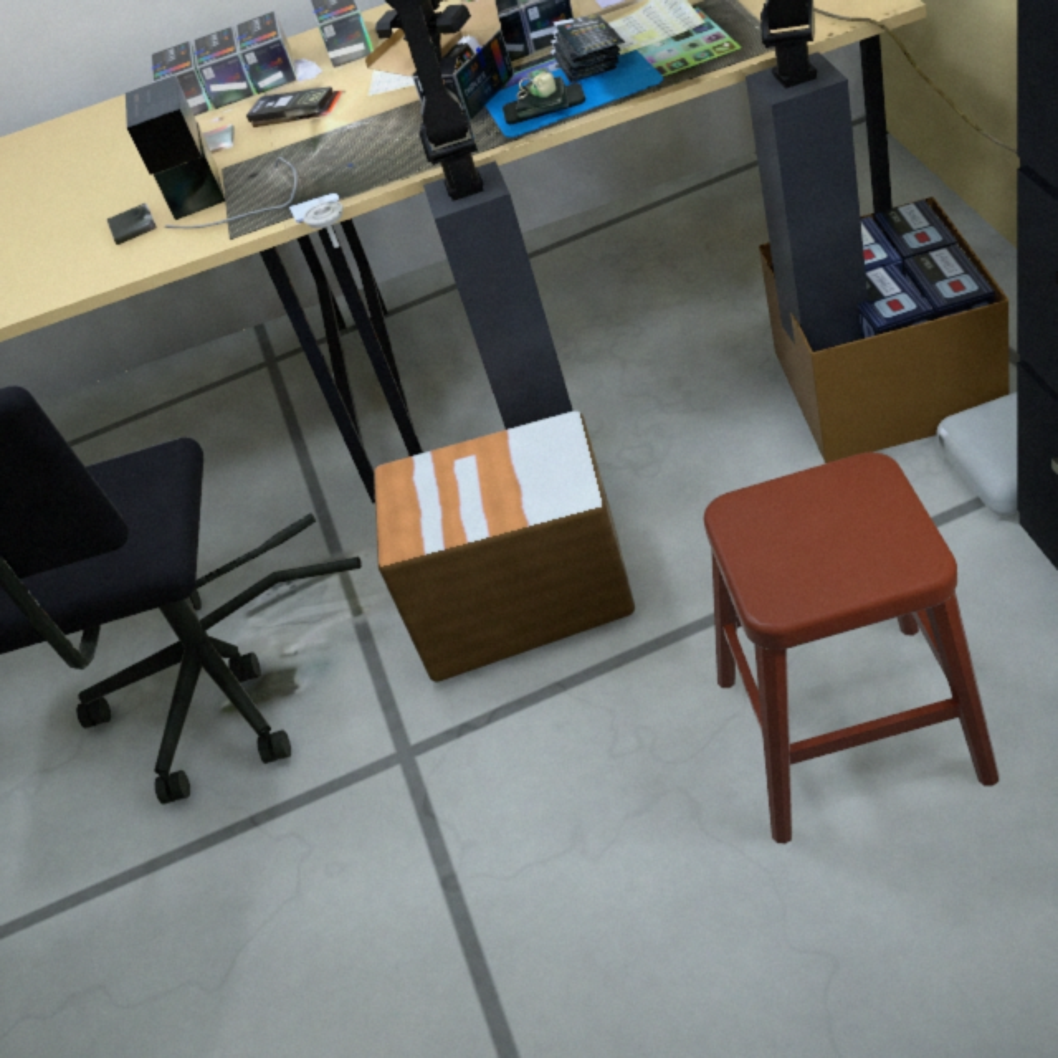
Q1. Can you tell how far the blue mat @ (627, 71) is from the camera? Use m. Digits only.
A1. 2.49

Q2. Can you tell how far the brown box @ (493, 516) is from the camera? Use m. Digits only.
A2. 2.31

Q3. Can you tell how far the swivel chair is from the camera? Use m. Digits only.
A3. 1.99

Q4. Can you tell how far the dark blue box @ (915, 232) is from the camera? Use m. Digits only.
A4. 2.69

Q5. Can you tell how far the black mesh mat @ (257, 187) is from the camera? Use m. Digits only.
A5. 2.54

